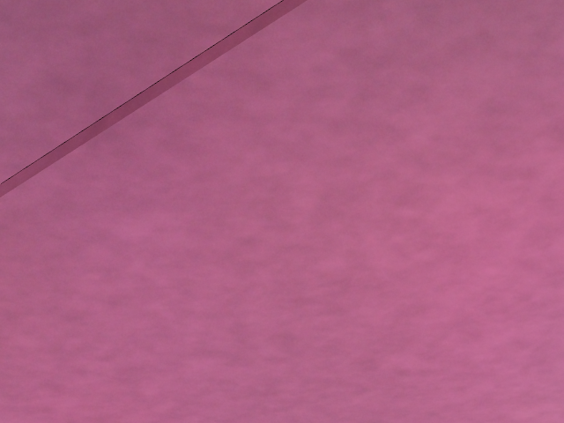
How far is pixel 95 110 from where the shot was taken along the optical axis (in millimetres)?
1459

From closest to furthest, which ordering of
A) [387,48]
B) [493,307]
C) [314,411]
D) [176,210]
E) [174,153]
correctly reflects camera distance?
1. [387,48]
2. [174,153]
3. [176,210]
4. [493,307]
5. [314,411]

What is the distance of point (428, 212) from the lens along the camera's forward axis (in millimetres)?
1658

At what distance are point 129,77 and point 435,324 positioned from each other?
2.361 ft

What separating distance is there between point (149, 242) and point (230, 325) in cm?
26.4

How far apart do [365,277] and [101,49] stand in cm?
58.0

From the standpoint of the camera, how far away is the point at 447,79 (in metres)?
1.42

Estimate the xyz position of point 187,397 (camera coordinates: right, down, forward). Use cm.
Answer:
(-15.2, 29.9, 208.6)

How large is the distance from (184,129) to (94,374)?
0.65 meters

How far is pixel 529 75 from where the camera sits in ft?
4.69

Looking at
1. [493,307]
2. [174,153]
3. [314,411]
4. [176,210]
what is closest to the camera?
[174,153]

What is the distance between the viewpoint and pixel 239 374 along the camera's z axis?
2027mm

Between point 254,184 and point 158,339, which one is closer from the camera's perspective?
point 254,184

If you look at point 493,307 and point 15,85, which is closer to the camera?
point 15,85

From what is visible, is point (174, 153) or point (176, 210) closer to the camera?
point (174, 153)

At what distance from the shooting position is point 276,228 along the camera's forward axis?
5.459ft

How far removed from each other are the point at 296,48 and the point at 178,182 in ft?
0.91

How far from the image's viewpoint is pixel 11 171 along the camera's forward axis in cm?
154.8

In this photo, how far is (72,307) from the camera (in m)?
1.80

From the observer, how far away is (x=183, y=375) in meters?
2.02

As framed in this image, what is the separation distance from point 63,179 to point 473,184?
0.50 m

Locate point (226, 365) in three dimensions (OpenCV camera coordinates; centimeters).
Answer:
(-8.6, 23.6, 199.4)

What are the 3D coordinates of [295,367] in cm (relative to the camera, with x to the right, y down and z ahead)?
(2.1, 24.1, 201.8)
